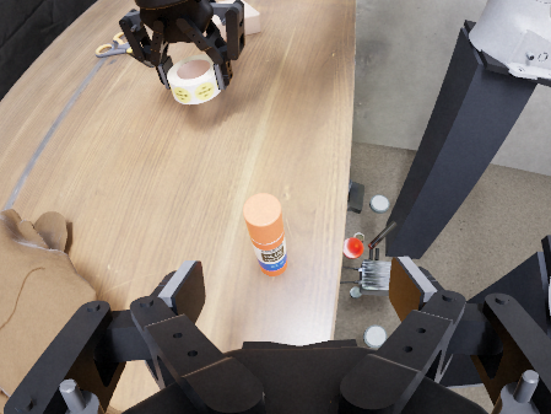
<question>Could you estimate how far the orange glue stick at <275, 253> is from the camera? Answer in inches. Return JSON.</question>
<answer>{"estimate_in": 10.4}</answer>
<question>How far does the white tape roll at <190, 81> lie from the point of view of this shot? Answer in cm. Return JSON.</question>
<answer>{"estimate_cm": 33.8}</answer>
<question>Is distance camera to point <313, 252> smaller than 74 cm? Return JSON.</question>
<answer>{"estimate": true}</answer>
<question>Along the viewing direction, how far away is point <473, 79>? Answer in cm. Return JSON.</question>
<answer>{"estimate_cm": 50.4}</answer>
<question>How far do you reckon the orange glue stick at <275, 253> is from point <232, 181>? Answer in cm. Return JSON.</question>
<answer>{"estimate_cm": 13.4}</answer>
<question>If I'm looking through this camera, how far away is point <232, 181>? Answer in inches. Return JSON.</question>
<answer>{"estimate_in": 14.5}</answer>
